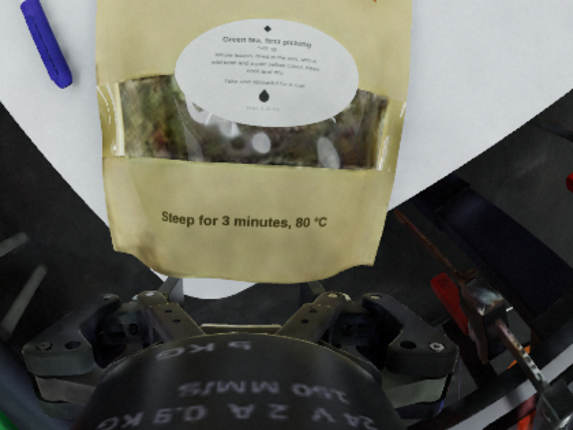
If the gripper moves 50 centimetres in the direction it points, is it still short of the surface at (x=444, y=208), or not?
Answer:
No
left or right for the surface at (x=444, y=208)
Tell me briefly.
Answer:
I'd say right.
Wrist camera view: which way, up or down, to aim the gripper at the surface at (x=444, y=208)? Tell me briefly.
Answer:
It's up.
